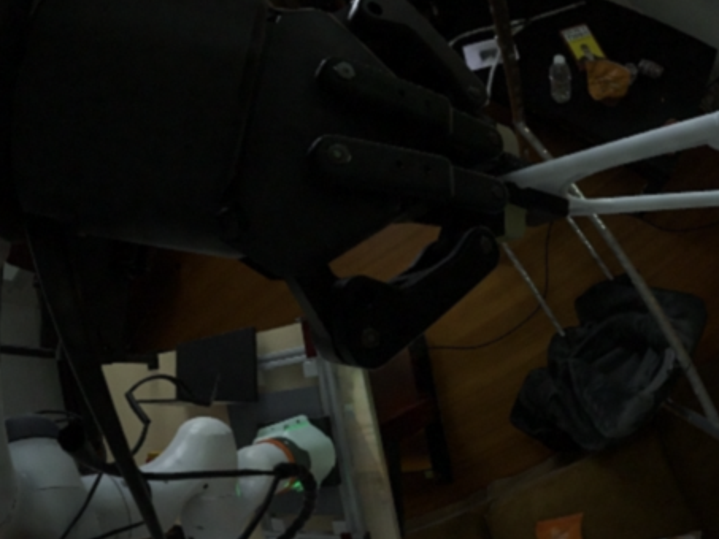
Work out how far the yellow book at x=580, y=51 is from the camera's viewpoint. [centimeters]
107.8 cm
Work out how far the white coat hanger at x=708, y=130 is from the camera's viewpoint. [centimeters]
8.1 cm
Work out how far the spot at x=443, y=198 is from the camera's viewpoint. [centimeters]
11.5 cm
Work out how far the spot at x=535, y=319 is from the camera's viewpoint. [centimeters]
146.7 cm
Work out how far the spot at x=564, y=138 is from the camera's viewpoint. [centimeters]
150.7 cm
